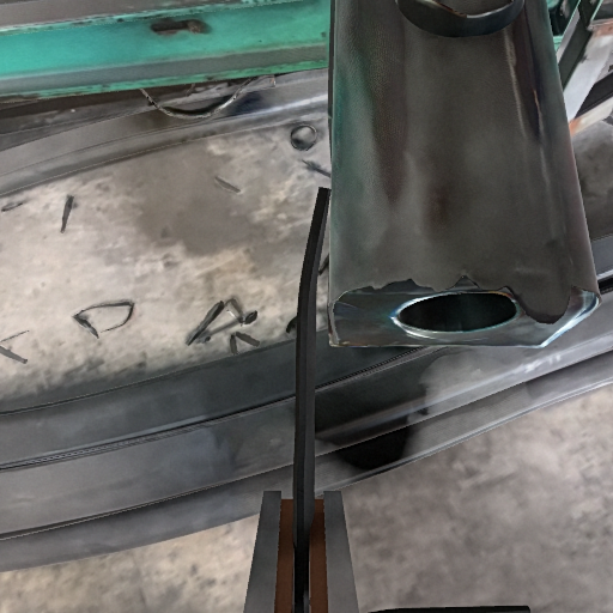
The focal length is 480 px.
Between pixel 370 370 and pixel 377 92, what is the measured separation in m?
0.693

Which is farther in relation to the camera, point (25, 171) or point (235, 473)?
point (25, 171)

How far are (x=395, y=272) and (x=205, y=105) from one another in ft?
4.201

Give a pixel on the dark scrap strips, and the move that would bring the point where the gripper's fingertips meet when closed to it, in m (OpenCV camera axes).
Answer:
[216, 311], offset (-0.222, -0.034, 1.068)

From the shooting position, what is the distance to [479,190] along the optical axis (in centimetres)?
22.4

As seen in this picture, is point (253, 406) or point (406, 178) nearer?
point (406, 178)

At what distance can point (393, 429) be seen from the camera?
0.902 meters

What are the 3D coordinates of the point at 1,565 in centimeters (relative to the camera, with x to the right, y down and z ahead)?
(-59.7, 50.8, 93.2)

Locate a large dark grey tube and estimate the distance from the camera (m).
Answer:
(490, 247), 0.214 m

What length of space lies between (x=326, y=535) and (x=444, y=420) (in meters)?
0.912

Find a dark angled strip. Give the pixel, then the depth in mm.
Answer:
[302, 487], 86 mm

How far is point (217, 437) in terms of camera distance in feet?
2.907

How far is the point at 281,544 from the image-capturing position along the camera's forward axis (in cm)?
9.0

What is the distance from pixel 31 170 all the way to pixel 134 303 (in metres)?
0.508

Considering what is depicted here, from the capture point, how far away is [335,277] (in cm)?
26.6

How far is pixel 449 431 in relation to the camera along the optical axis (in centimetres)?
93.6

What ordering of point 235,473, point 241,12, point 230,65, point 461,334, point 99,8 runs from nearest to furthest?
point 461,334, point 99,8, point 241,12, point 230,65, point 235,473

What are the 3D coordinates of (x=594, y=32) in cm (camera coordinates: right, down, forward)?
(34.5, -32.8, 57.0)

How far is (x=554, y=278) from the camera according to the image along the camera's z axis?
8.41 inches

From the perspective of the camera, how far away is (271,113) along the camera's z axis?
1.316 metres
